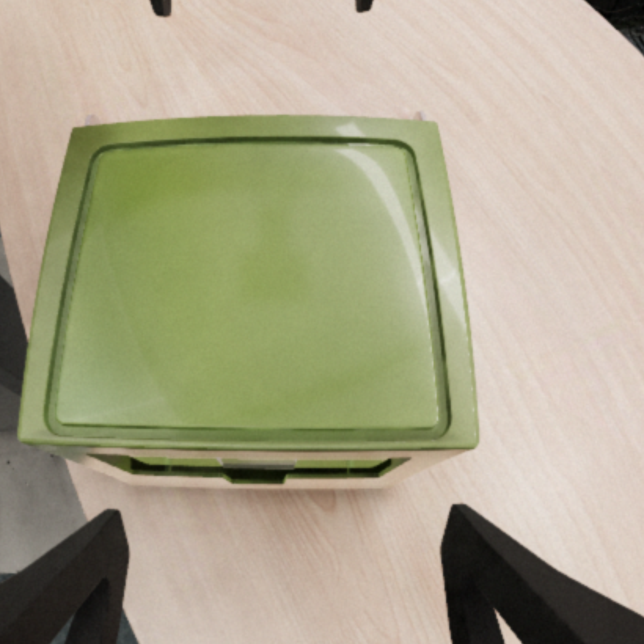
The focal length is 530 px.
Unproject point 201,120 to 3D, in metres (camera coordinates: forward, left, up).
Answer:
(0.185, 0.043, 0.076)

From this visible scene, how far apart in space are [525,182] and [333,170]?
22.2 cm

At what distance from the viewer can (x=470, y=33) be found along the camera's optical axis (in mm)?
412

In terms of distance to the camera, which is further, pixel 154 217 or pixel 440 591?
pixel 440 591

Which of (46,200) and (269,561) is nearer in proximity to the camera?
(269,561)

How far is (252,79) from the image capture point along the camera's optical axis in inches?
14.47

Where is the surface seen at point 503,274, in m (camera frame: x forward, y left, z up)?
(0.317, -0.112, 0.031)

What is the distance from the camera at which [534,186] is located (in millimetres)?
347

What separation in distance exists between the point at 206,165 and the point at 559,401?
9.13 inches

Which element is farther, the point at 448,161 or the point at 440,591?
the point at 448,161

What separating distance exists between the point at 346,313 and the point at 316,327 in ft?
0.033

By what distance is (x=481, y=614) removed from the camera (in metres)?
0.088

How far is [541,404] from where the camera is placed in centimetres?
28.6

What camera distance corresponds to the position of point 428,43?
1.312 ft

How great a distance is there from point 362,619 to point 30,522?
512 mm

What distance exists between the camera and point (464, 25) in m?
0.416

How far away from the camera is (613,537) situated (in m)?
0.259

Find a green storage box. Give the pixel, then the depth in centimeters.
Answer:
[305, 256], 16.6 centimeters
